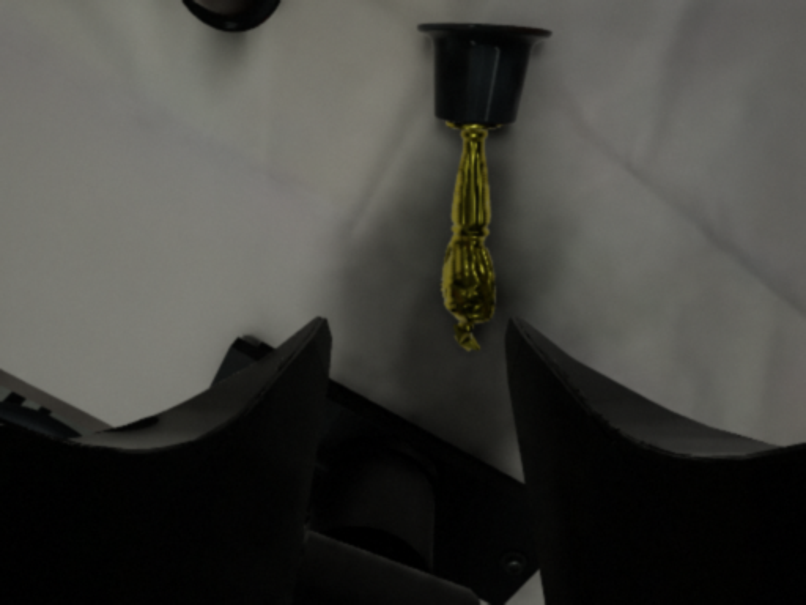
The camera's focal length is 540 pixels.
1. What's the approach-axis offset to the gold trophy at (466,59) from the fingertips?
99 mm
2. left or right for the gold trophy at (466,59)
right
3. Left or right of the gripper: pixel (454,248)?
right
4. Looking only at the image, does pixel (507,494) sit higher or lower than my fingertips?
lower
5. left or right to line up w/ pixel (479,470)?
right
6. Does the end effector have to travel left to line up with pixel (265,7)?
yes
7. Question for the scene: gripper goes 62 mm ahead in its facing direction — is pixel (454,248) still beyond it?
yes
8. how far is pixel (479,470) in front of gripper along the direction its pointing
16 mm
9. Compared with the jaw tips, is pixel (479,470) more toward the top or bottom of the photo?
bottom
